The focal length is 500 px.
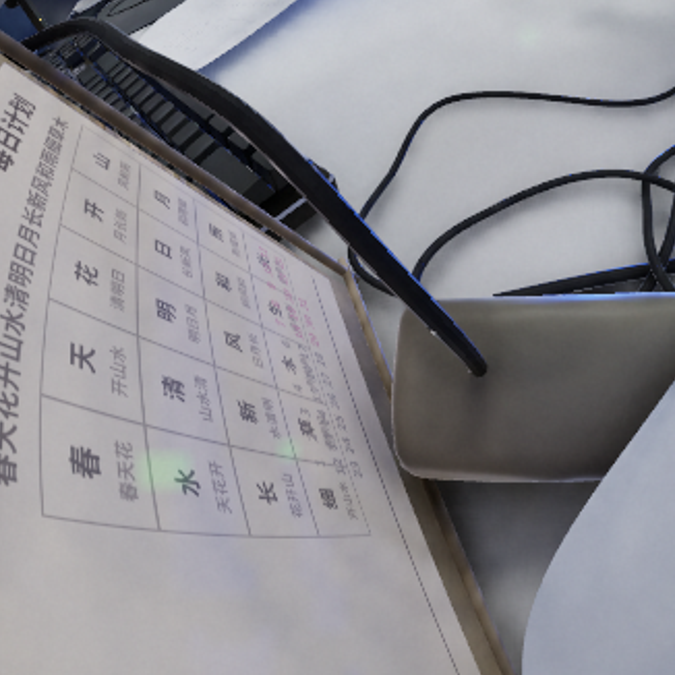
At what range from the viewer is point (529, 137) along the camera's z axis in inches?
7.69

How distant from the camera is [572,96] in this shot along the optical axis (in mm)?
199

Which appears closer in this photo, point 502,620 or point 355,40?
point 502,620

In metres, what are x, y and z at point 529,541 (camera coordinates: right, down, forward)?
(0.053, 0.060, 0.128)

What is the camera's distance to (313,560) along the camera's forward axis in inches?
3.17

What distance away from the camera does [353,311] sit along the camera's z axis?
17.1 centimetres

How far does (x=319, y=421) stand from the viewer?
4.26 inches

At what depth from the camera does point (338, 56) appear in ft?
0.910

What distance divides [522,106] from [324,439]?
0.615 feet

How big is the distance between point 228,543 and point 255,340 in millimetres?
47

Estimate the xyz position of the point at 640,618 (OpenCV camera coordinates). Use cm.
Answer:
(5.3, 5.3, 7.0)

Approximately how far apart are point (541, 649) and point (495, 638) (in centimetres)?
4.6

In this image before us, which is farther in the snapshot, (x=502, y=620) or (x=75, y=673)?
(x=502, y=620)

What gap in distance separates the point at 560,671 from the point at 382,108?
0.245 metres

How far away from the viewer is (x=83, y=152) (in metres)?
0.087

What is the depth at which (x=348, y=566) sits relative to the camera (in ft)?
0.284

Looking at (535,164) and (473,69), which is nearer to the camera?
(535,164)

